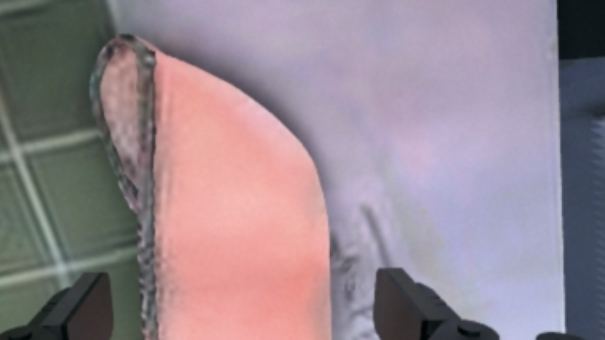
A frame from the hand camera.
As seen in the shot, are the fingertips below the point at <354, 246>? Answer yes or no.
Yes.

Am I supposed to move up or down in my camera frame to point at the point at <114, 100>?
Up.

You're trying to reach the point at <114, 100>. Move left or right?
Left.

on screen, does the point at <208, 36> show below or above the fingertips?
Above.

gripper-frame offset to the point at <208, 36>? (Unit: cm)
1.2 centimetres left / 8.2 centimetres up / 3.2 centimetres forward.

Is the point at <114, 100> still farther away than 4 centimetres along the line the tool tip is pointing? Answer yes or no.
No.

